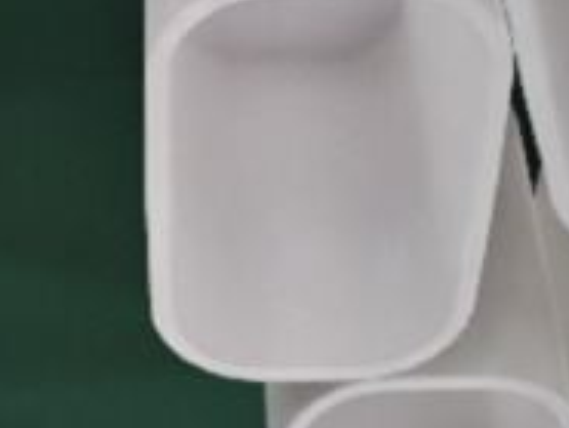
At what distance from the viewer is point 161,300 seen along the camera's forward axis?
0.162 m

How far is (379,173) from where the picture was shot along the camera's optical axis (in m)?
0.185

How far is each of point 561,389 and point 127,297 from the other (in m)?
0.068

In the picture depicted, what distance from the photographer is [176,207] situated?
0.175 m

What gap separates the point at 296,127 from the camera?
19.1 centimetres

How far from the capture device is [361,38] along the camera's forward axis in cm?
19.6

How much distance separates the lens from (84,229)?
8.58 inches

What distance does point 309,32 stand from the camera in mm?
195

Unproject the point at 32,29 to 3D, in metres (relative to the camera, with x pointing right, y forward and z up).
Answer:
(-0.026, 0.195, 0.019)

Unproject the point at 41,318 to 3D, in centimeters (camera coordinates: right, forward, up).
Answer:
(-3.0, 22.9, -1.3)

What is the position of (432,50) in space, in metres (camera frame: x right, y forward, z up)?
(0.014, 0.176, 0.015)

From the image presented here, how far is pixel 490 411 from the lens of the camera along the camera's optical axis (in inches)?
8.57

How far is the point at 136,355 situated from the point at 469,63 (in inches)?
3.64

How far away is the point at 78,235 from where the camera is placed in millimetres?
219
